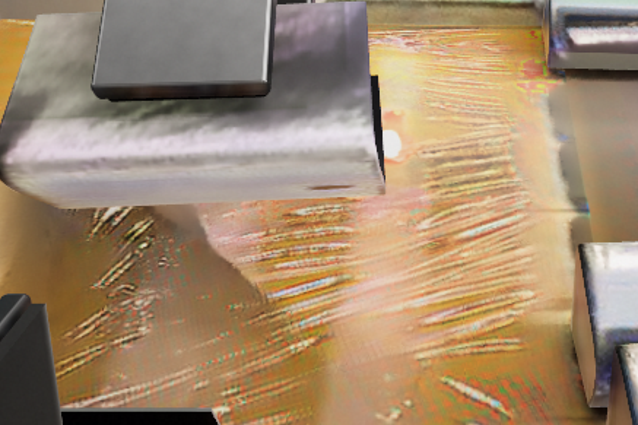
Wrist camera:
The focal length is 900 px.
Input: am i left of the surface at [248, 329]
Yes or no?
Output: no
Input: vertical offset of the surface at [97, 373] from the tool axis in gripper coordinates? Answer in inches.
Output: down 3.2
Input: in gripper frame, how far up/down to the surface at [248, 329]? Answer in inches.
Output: down 3.0
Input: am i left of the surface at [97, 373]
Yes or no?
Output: no
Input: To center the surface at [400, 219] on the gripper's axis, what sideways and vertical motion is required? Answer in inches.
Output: left 0.1 / down 2.3
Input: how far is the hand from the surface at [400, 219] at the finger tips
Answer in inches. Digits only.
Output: 7.4
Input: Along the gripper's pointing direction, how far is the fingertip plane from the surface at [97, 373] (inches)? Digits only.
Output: 4.8
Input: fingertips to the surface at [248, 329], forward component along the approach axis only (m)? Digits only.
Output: 0.136
